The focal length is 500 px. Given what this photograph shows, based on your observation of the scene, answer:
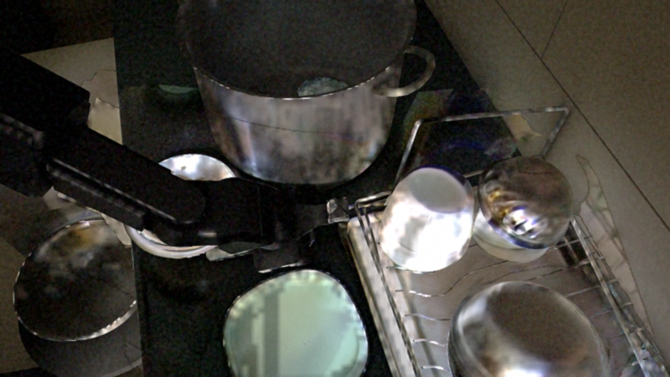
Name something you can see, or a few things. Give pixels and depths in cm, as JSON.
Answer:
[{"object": "white cup", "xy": [432, 236], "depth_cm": 60.6}, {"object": "shiny metal bowl", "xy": [529, 190], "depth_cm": 60.2}, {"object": "metal dish rack", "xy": [410, 349], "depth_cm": 58.7}]

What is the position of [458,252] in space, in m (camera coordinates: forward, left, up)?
(0.636, -0.157, -0.081)

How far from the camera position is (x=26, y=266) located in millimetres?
1099

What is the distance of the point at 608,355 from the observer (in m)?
0.546

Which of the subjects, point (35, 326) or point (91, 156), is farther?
point (35, 326)

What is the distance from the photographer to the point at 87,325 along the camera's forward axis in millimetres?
1118

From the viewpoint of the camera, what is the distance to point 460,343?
563 millimetres

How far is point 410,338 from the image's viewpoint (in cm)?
65.4

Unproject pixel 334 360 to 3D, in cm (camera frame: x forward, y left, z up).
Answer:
(63.8, 0.0, -22.0)

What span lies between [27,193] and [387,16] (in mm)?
531

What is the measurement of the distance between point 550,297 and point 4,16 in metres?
1.885

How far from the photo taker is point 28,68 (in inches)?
18.91

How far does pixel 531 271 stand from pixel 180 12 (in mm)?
598

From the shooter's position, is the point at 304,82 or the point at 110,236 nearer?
the point at 304,82

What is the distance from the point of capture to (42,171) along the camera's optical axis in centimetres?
48.5

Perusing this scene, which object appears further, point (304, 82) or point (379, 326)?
point (304, 82)

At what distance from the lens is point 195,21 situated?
70.2 cm

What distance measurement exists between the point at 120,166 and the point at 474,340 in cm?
41.1
